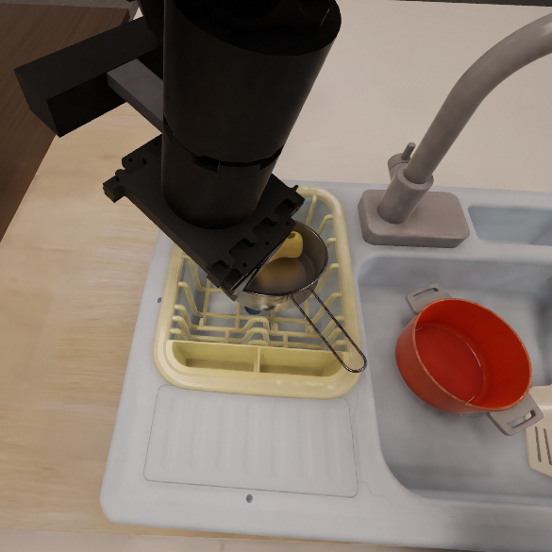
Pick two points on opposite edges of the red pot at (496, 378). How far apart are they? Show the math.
Physical size ≈ 9.1 cm
Opposite edges: (447, 412), (495, 313)
Apparent size = √((495 − 447)² + (412 − 313)²) = 110 px
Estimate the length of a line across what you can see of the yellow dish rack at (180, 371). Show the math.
Physical size ≈ 13.2 cm
Opposite edges: (160, 306), (324, 400)
Apparent size = √((324 − 160)² + (400 − 306)²) = 189 px
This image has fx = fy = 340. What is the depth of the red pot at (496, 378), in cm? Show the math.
Distance from the camera = focal length × physical size / apparent size = 340 × 9.1 / 110 = 28.1 cm
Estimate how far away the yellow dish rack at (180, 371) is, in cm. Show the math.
Distance from the camera = focal length × physical size / apparent size = 340 × 13.2 / 189 = 23.7 cm
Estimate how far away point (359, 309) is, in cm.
26.5
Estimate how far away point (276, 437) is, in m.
0.216
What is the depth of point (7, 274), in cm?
38.0
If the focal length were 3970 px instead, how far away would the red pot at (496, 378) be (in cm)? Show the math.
Distance from the camera = focal length × physical size / apparent size = 3970 × 9.1 / 110 = 328.4 cm
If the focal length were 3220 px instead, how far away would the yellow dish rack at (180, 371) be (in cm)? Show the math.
Distance from the camera = focal length × physical size / apparent size = 3220 × 13.2 / 189 = 224.9 cm
